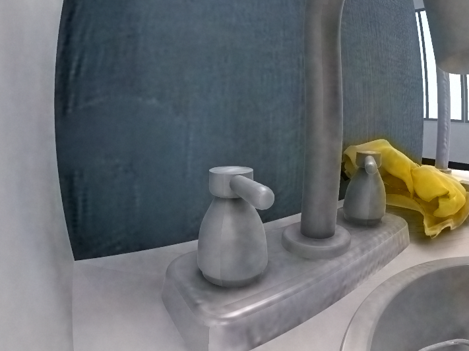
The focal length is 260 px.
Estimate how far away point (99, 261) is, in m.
0.126
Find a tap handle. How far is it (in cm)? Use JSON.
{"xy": [218, 259], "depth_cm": 8.8}
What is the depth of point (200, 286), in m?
0.091
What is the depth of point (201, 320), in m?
0.073
